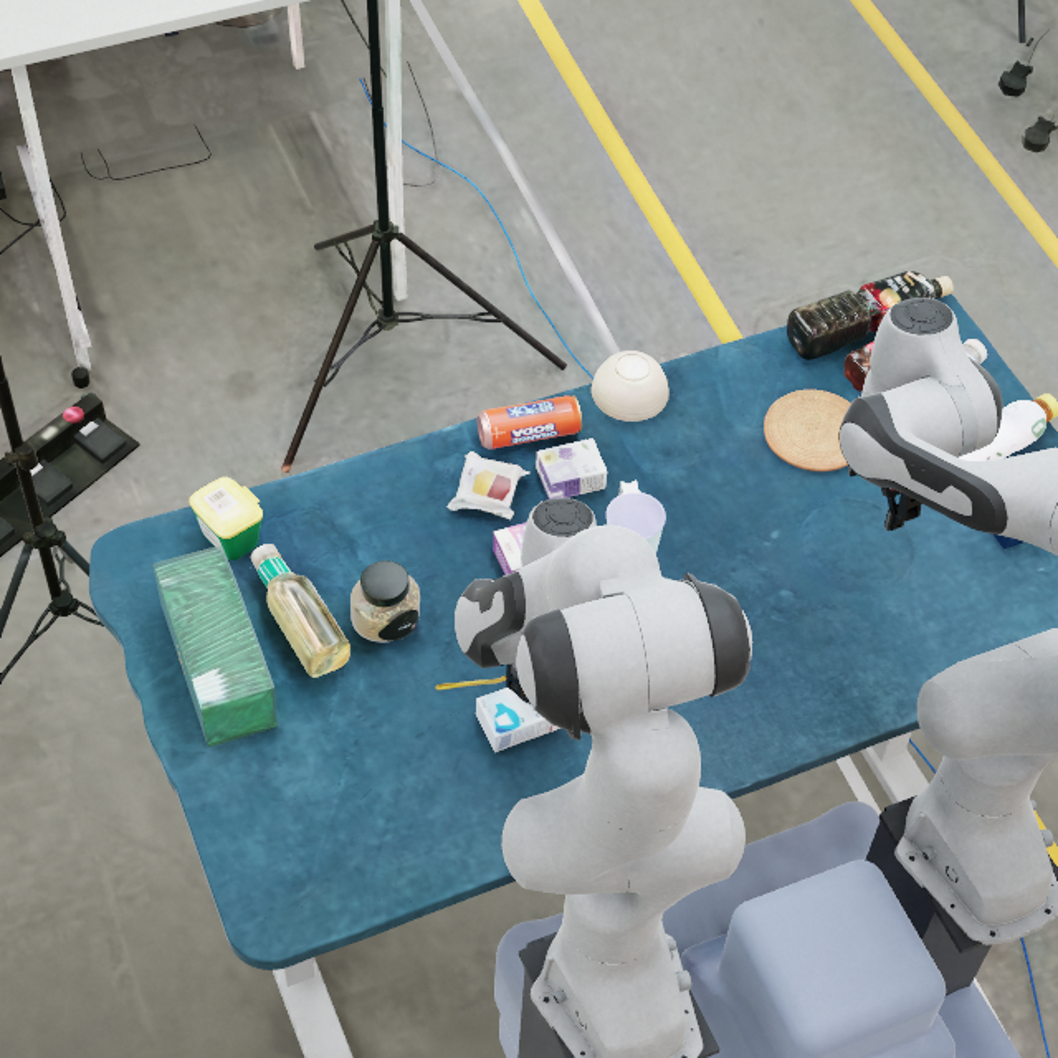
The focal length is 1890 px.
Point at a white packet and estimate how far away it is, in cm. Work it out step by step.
Location: (488, 475)
Edges: (461, 479), (512, 497)
Size in the image = sqrt((512 - 461)**2 + (497 - 479)**2) = 54 px
Actual size ~ 7.8 cm
Depth = focal length * actual size / size in the image = 1890 * 7.8 / 54 = 273.0 cm
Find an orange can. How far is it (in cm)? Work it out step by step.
Location: (546, 412)
Edges: (478, 431), (580, 412)
Size in the image = sqrt((580 - 478)**2 + (431 - 412)**2) = 104 px
Actual size ~ 15.2 cm
Depth = focal length * actual size / size in the image = 1890 * 15.2 / 104 = 276.2 cm
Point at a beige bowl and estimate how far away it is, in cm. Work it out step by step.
Location: (624, 395)
Edges: (591, 386), (667, 386)
Size in the image = 667 - 591 = 76 px
Actual size ~ 11.2 cm
Depth = focal length * actual size / size in the image = 1890 * 11.2 / 76 = 278.5 cm
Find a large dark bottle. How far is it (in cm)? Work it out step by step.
Location: (834, 331)
Edges: (788, 339), (942, 286)
Size in the image = sqrt((942 - 788)**2 + (339 - 286)**2) = 163 px
Actual size ~ 26.5 cm
Depth = focal length * actual size / size in the image = 1890 * 26.5 / 163 = 307.3 cm
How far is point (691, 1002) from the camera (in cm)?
224.4
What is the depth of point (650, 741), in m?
1.734
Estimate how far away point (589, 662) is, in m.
1.702
